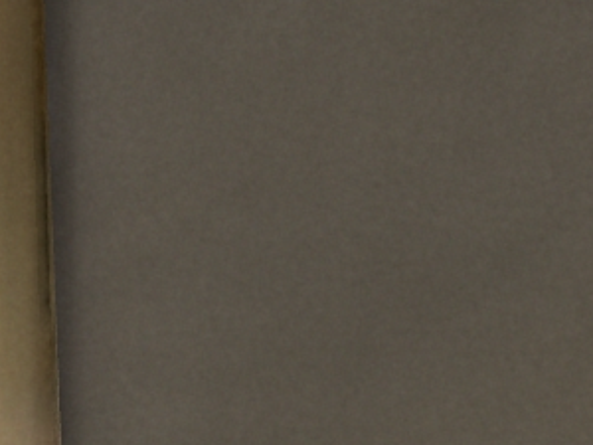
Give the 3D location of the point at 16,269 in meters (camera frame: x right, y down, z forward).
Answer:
(-0.070, 0.012, 0.372)

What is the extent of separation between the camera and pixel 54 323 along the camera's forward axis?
0.385m

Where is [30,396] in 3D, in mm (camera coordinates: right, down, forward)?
(-69, 45, 383)

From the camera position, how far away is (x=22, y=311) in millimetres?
375

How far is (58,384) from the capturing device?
0.393 metres

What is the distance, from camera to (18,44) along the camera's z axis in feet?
1.173

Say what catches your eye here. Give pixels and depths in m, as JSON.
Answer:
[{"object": "hammer", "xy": [4, 366], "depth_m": 0.378}]

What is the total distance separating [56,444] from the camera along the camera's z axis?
1.291 feet

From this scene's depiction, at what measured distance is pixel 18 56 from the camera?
358 millimetres

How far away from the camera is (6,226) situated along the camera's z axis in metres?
0.368

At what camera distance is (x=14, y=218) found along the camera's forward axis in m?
0.368
